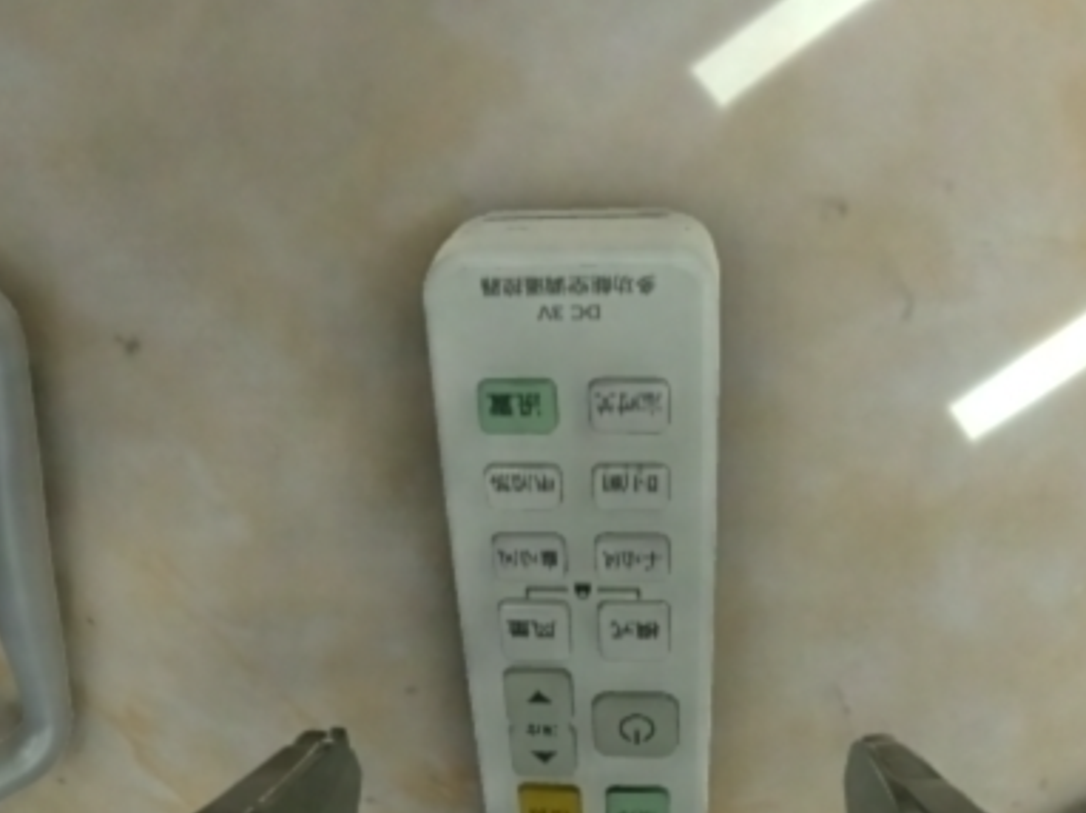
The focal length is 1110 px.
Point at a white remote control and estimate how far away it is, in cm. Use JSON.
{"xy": [587, 521], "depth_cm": 14.5}
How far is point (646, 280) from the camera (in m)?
0.128
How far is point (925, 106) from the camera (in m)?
0.133
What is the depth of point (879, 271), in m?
0.145
